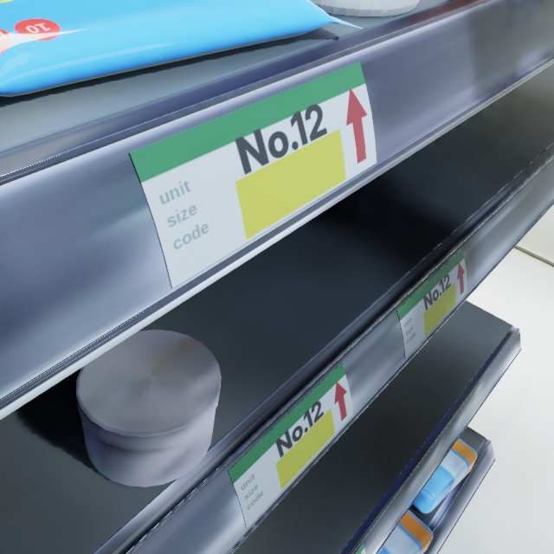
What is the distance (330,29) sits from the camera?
204mm

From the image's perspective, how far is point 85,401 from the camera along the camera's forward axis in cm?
24.5

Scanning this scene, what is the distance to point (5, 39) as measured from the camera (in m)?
0.130

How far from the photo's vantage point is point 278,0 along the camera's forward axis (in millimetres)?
174

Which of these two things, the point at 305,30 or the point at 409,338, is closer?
the point at 305,30

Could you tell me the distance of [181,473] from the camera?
0.264 meters

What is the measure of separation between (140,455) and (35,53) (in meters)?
0.163

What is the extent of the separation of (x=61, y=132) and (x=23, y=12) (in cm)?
3.1

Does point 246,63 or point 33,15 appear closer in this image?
point 33,15

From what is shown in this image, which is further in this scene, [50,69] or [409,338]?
[409,338]

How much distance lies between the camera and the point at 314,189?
180 millimetres

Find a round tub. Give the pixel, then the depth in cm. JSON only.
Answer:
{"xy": [132, 421], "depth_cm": 24.1}

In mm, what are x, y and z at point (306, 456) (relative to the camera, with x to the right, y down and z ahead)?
(15, 90, 318)

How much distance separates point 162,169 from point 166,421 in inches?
5.17

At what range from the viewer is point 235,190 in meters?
0.155

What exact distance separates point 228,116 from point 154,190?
0.029 meters

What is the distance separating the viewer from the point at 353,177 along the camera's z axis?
195 millimetres

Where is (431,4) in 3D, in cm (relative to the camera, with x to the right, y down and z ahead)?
(5.9, -10.4, 24.2)
